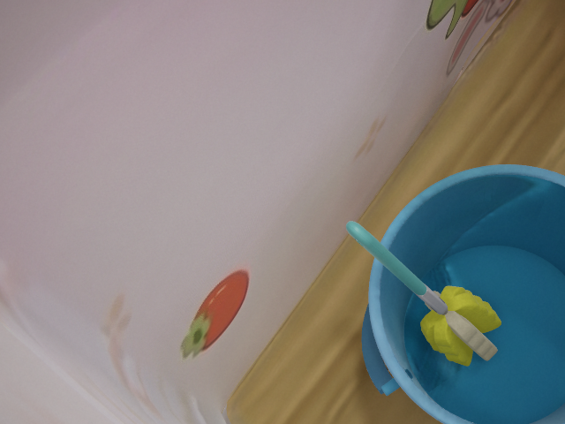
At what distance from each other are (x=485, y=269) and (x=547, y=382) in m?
0.107

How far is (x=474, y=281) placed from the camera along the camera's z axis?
2.754ft

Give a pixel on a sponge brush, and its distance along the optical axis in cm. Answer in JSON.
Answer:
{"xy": [448, 316], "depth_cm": 77.4}

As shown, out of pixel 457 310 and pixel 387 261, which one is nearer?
pixel 387 261

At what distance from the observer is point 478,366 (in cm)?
81.5

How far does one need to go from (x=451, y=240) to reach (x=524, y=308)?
3.38 inches

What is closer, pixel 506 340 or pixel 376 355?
pixel 376 355

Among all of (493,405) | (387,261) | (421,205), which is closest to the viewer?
(387,261)

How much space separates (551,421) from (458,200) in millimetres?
181

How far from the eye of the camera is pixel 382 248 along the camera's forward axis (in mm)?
651

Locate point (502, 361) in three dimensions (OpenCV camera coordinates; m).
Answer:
(0.184, 0.125, 0.814)

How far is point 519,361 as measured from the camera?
0.812 metres

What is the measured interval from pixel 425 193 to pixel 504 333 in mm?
168

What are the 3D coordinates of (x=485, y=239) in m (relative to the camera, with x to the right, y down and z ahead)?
(0.174, 0.024, 0.836)

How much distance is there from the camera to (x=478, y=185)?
2.442 ft

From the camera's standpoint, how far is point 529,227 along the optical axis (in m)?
0.801

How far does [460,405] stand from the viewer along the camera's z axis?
31.76 inches

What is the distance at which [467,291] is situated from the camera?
80.3cm
